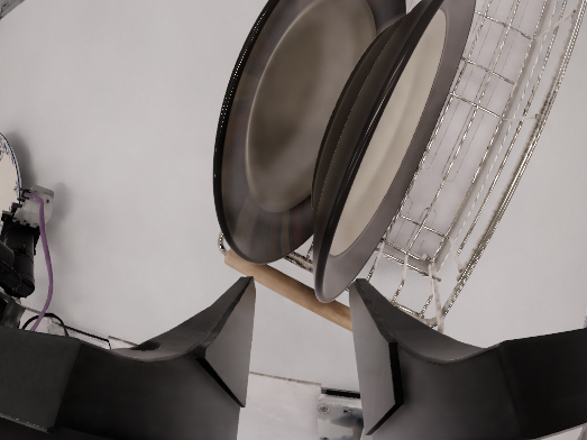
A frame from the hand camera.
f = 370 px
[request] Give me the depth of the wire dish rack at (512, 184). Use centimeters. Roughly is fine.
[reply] About 21 cm.
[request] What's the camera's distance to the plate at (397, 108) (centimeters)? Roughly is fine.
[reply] About 26 cm.
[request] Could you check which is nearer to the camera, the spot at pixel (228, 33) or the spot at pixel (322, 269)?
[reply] The spot at pixel (322, 269).
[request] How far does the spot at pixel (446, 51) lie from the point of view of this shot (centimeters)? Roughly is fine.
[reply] About 24 cm.
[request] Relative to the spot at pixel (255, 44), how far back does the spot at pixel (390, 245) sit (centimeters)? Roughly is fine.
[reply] About 22 cm.
